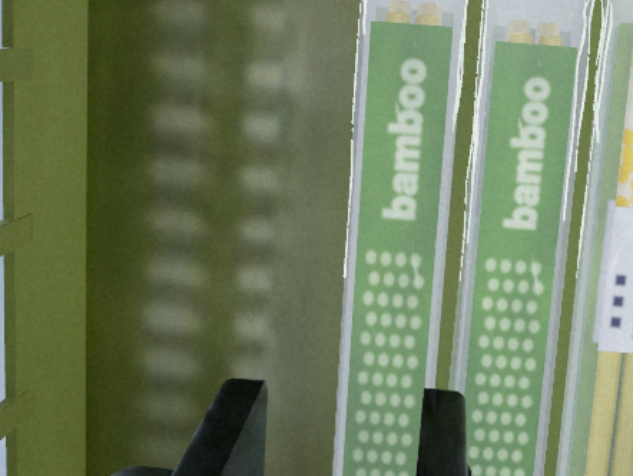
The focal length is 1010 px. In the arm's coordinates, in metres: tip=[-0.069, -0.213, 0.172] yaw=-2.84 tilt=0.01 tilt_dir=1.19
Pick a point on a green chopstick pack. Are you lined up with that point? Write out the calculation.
Green chopstick pack: pixel (413, 139)
Spot straight below the gripper: (383, 276)
Offset right in the image ≈ 0.005 m
Offset up in the image ≈ 0.034 m
Image right, in the arm's axes = (cos(yaw), sin(yaw)) = (cos(-2.84), sin(-2.84)) = (-0.955, -0.297)
Image up, in the arm's axes = (-sin(yaw), cos(yaw)) = (0.297, -0.955)
Move = offset right × image right + offset up × image up = 0.005 × (-0.955, -0.297) + 0.034 × (0.297, -0.955) = (0.005, -0.034) m
Target = tip + move = (-0.069, -0.213) + (0.005, -0.034) = (-0.064, -0.247) m
Distance to move = √(0.005² + (-0.034)²) = 0.034 m
Lined up (within 0.02 m)? 0.034 ≥ 0.02, so no
